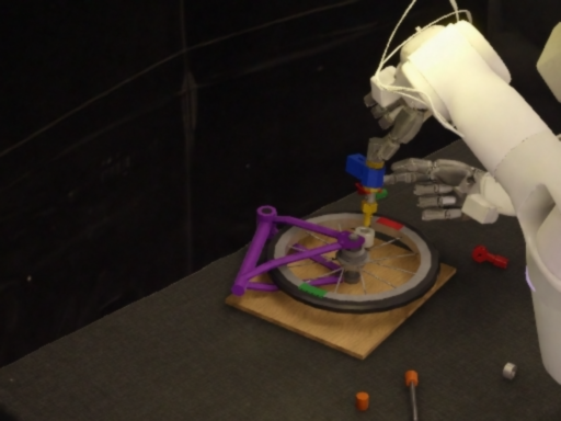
* **measured depth of the bicycle wheel at pixel (362, 275) (metres):** 2.9
* **measured depth of the surface at (128, 325) (metres):** 2.8
* **measured depth of the lever at pixel (483, 257) (metres):** 3.0
* **measured depth of the tommy bar at pixel (413, 380) (metres):** 2.7
* **measured depth of the surface at (375, 388) (metres):** 2.7
* **measured depth of the surface at (436, 54) (metres):** 2.3
